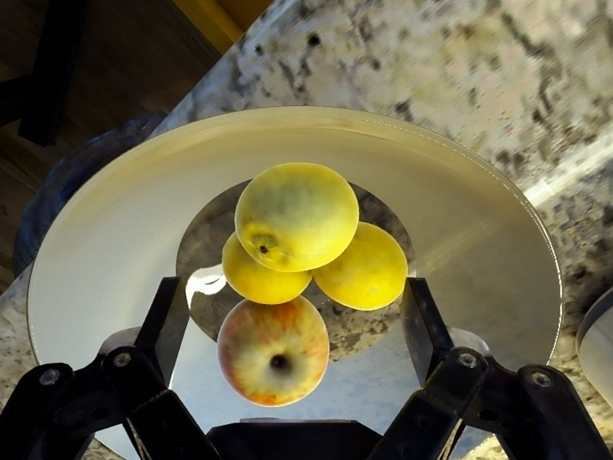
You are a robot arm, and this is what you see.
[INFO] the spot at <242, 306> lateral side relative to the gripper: left
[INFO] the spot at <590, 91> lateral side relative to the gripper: right
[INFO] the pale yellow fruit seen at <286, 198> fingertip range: 45 mm
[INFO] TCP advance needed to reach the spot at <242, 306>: 76 mm
